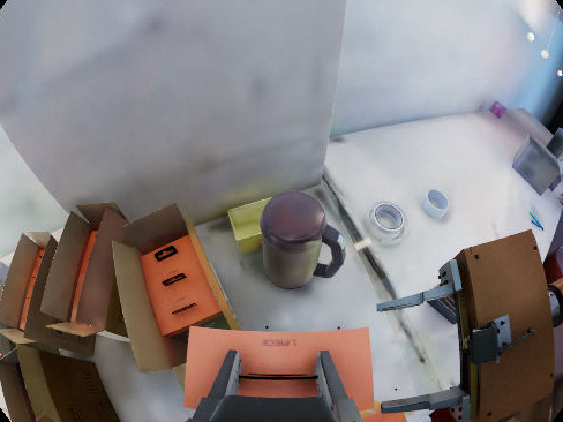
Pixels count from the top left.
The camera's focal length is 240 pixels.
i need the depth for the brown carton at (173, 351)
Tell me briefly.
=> 31.1 centimetres.
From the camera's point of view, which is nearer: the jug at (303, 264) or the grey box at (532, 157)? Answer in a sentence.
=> The jug sits closer.
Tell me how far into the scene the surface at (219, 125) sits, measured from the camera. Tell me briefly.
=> Approximately 44.0 centimetres.
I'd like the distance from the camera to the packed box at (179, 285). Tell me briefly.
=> Looks like 35.7 centimetres.
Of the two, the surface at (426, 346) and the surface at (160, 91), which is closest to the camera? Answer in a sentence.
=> Pretty sure it's the surface at (160, 91).
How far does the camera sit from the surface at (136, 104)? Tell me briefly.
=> Approximately 32.9 centimetres.
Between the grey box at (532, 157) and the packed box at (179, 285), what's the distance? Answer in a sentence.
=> That's roughly 156.8 centimetres.
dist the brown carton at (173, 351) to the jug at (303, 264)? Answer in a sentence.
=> That's roughly 28.0 centimetres.
